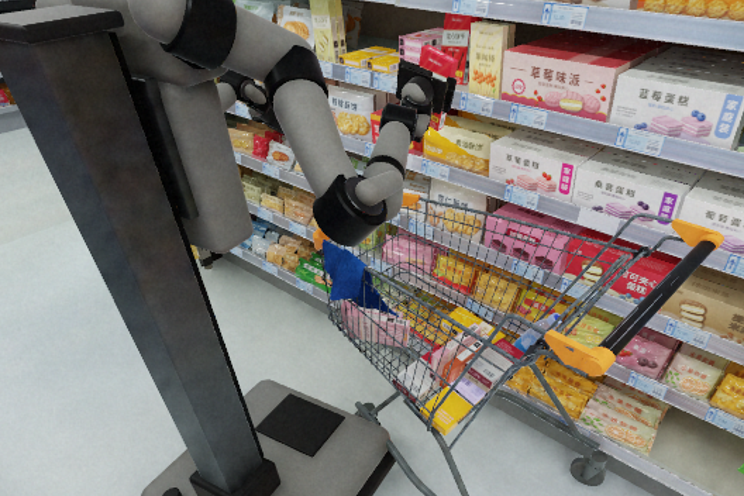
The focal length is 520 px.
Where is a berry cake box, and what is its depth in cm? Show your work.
Position in the image: (512, 154)
Endpoints: (530, 184), (540, 145)
Size in pixels = √((540 − 530)² + (184 − 145)²) = 40 px
Physical size ≈ 9.4 cm
Depth = focal length × physical size / size in pixels = 520 × 9.4 / 40 = 122.2 cm
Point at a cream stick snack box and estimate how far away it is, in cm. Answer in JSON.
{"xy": [481, 75], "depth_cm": 119.3}
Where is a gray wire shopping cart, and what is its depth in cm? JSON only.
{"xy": [617, 340], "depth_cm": 71.5}
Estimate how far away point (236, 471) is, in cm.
115.8
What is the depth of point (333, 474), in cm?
131.2
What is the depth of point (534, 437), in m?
1.66
